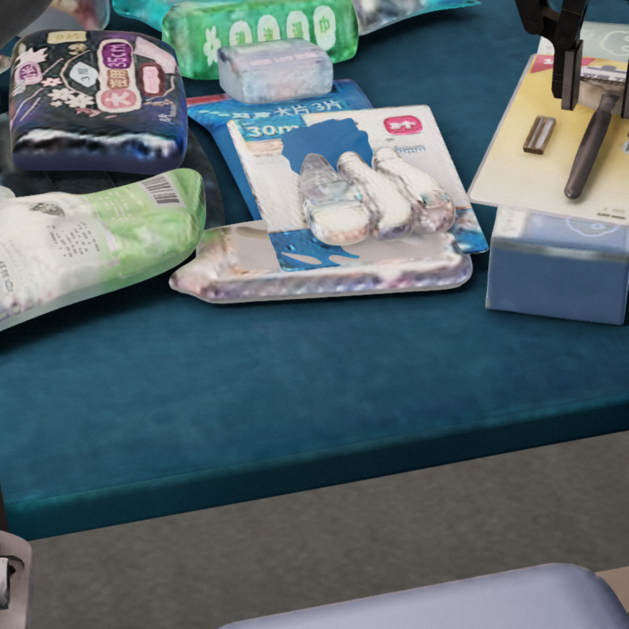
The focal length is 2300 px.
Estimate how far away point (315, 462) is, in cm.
119.1
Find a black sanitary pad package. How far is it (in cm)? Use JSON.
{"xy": [135, 75], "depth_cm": 143.6}
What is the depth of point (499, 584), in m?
1.054
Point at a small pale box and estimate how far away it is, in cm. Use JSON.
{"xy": [305, 76], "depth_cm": 146.8}
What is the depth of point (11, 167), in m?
1.401
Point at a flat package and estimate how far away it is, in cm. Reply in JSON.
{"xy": [248, 250], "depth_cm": 131.3}
